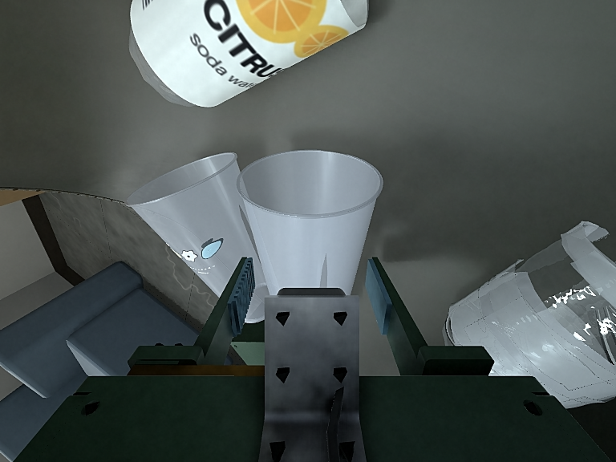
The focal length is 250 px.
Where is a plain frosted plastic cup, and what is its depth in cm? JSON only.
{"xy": [323, 200], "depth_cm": 19.3}
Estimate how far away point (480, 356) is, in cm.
9.5
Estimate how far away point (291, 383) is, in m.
0.07
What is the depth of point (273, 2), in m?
0.09
